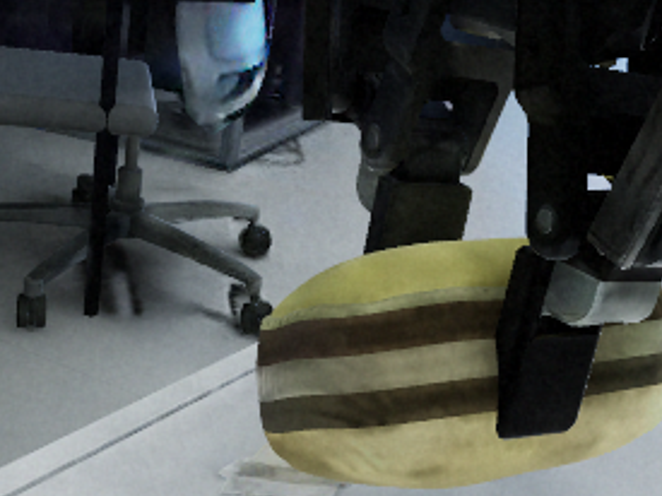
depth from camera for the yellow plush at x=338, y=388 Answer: 212 mm
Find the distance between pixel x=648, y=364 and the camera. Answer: 238 mm
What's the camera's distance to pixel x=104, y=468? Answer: 280 mm
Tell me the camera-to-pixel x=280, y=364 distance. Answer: 225 mm
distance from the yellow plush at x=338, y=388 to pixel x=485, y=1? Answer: 79 mm
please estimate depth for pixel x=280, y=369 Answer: 225 mm
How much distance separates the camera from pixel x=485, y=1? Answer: 223 mm
